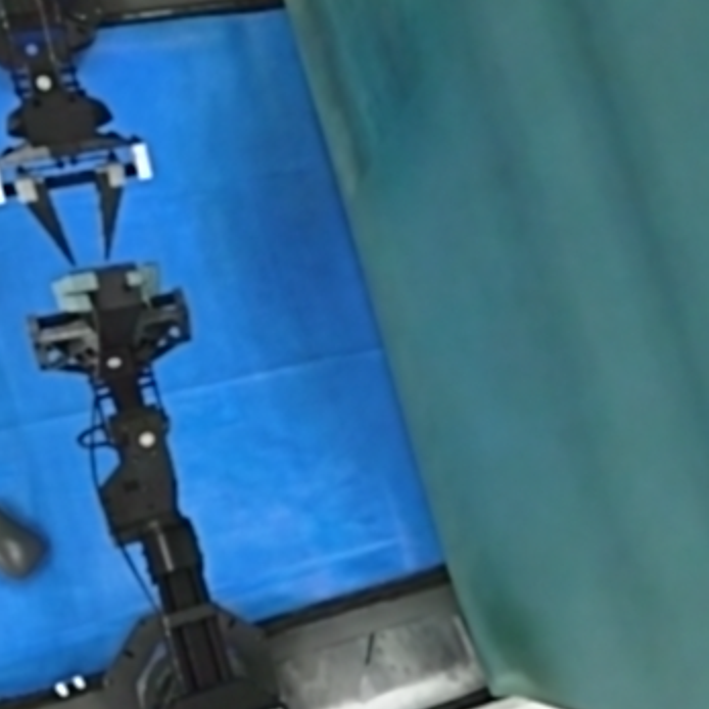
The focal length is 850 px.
1. What depth does the camera see point column 80, row 13 at? (in mm) Answer in a sentence.
Point column 80, row 13 has a depth from the camera of 1184 millimeters.
2. distance point column 223, row 491 and point column 260, row 462
(in mm) Answer in a sentence.
A straight line from point column 223, row 491 to point column 260, row 462 would be 63 millimeters long.
3. What is the distance between the camera and point column 260, row 462? (in mm) Answer in a sentence.
Point column 260, row 462 appears at a camera distance of 1134 millimeters.
4. point column 256, row 23 further than 2000 millimeters from cam
Nope
5. Does point column 223, row 491 lie beyond 2000 millimeters of the camera?
Nope
6. Tell me the distance from the camera to point column 415, row 109. (in mm) Answer in a sentence.
Point column 415, row 109 appears at a camera distance of 1039 millimeters.
7. Range to point column 376, row 511? (in mm) Answer in a sentence.
The camera is separated from point column 376, row 511 by 1157 millimeters.
8. What's the depth to point column 313, row 280? (in mm) Answer in a sentence.
Point column 313, row 280 lies at roughly 1219 millimeters from the camera.
